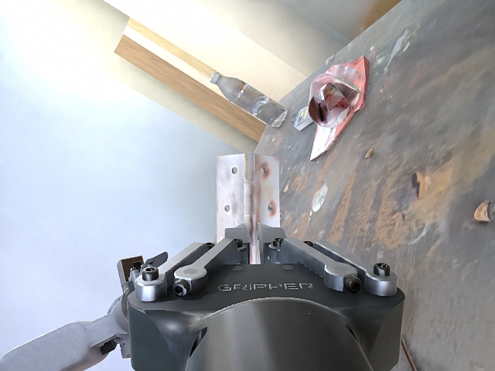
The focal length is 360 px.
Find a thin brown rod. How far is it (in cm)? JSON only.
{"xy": [412, 368], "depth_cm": 27.9}
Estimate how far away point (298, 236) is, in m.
0.567
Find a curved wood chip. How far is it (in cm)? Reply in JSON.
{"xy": [479, 214], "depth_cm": 29.0}
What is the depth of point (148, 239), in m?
2.075
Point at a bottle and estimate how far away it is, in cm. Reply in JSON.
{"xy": [275, 117], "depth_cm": 96.8}
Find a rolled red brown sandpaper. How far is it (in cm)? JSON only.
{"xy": [321, 108], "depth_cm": 69.1}
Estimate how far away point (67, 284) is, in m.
1.909
